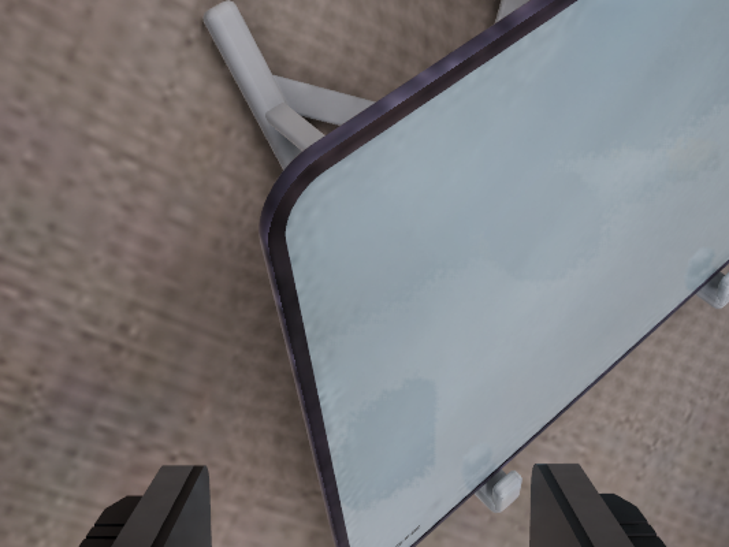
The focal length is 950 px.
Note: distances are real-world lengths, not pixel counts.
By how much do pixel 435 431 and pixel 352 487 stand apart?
0.035 metres

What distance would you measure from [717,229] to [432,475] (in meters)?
0.157

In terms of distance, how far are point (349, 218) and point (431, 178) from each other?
23 mm

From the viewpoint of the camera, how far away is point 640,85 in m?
0.245

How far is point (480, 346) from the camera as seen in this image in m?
0.279

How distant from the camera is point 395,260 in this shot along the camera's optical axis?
0.212 m

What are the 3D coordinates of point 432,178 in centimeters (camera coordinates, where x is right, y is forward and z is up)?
(1.5, 20.1, 2.0)

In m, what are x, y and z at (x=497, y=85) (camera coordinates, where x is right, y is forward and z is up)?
(0.028, 0.196, 0.039)

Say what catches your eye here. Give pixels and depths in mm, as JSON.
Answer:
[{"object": "folding stand", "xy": [275, 105], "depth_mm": 336}]

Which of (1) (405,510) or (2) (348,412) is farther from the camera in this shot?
(1) (405,510)

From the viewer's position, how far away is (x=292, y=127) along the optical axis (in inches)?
12.91

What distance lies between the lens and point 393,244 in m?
0.207

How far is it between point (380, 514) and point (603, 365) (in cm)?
12.7

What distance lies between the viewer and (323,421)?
0.771 ft

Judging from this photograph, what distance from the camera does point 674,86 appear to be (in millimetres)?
261

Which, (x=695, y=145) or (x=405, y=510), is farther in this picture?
(x=405, y=510)

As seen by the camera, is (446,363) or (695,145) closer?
(446,363)

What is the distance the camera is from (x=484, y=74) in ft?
0.626
